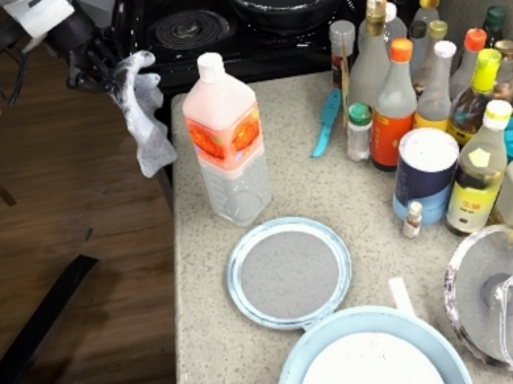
need width of the sauce bottle located at (467, 209)
In centimetres, please. Answer in a sentence. Answer: I'd estimate 6cm.
In this image, which is closer: the light blue bowl located at (439, 349) or the sauce bottle located at (467, 209)? Answer in a sentence. Answer: The light blue bowl is nearer the lens.
How far away does the grey towel sit from the point where this was shot (centimetres)? Answer in a sentence. Answer: I'd say 77cm.
Calculate the distance from the sauce bottle located at (467, 209) to the grey towel located at (133, 111). In centimetres, please. Answer in a sentence. Answer: It comes to 53cm.
